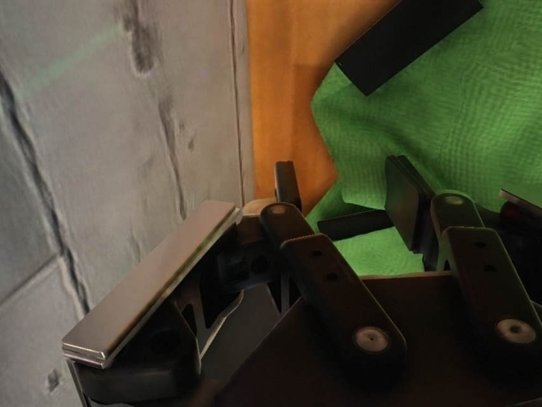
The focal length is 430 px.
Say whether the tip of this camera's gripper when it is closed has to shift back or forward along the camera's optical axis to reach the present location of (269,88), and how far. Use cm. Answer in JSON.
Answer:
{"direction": "forward", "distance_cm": 2.2}

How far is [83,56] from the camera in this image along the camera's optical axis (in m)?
0.102

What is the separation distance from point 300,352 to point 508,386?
0.116 ft

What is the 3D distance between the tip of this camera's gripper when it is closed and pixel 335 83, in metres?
0.038

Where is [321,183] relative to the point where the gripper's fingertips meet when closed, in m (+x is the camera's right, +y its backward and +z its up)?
(-0.002, -0.041, 0.000)

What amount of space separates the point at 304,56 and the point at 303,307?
0.122m

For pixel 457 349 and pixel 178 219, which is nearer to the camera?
pixel 457 349

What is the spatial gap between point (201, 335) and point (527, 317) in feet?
0.240

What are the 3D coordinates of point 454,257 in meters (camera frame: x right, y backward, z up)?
(0.041, -0.097, -0.012)

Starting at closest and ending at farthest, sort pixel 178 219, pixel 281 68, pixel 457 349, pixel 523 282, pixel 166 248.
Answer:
pixel 457 349 → pixel 166 248 → pixel 523 282 → pixel 178 219 → pixel 281 68

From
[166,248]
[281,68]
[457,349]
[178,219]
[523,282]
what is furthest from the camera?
[281,68]

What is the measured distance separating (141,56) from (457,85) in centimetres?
11.3

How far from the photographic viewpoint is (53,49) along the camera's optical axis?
0.094 metres

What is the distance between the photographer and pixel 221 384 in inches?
3.27

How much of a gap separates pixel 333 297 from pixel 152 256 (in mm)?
43

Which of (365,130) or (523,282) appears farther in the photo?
(365,130)

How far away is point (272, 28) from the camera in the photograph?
0.179 meters

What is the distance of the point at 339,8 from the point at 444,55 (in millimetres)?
43

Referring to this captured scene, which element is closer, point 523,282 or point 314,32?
point 523,282

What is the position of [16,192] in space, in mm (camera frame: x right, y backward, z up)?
(-54, -92, 2)

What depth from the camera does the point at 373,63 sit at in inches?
6.50

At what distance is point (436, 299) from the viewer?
0.093m

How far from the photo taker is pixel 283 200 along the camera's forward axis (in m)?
0.136

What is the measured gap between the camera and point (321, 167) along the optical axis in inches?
8.21

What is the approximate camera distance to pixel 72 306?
4.56 inches

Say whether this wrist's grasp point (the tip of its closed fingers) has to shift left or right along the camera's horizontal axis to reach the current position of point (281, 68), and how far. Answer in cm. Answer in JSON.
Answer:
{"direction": "left", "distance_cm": 2.2}

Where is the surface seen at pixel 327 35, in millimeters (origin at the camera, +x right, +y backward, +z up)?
(23, -173, 67)
